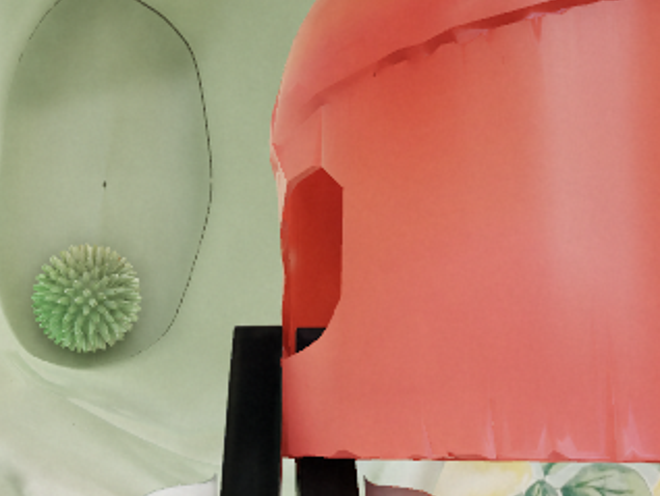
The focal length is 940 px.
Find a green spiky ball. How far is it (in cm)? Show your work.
Pixel: (69, 291)
Edges: (33, 288), (140, 308)
Apparent size = √((140 − 33)² + (308 − 288)²) = 109 px
Physical size ≈ 4.4 cm
Depth = focal length × physical size ÷ apparent size = 940 × 4.4 ÷ 109 = 37.9 cm
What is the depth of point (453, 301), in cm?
9.0
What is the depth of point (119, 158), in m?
0.43
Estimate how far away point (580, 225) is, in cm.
8.3
